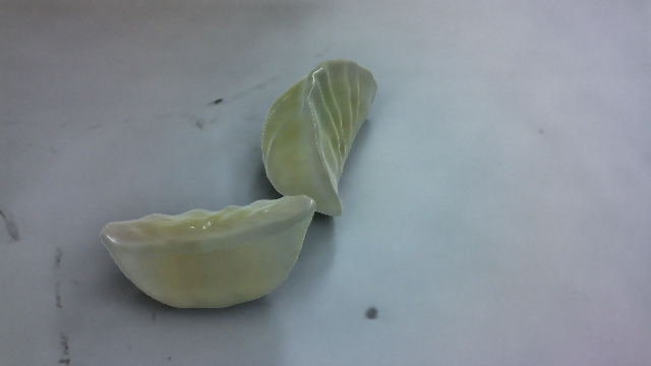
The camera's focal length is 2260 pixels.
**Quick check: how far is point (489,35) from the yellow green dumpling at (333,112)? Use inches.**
3.1

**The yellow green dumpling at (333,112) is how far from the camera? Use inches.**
25.8

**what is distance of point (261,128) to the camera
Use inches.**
26.8

